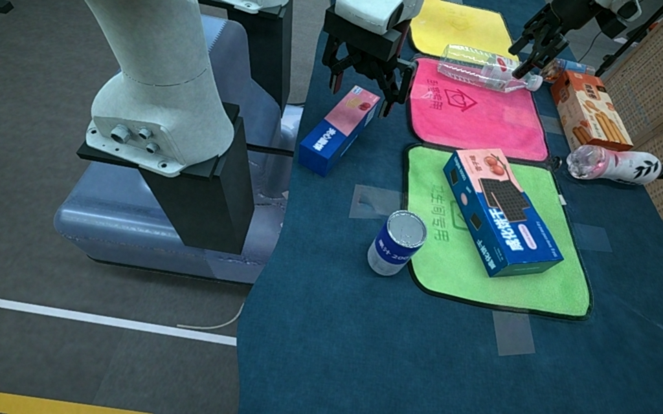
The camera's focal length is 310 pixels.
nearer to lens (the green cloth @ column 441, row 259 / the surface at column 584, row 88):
The green cloth @ column 441, row 259
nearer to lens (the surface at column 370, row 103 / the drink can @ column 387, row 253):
The drink can @ column 387, row 253
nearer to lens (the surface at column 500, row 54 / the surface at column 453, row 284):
The surface at column 453, row 284
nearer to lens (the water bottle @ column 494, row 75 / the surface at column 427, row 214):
The surface at column 427, row 214
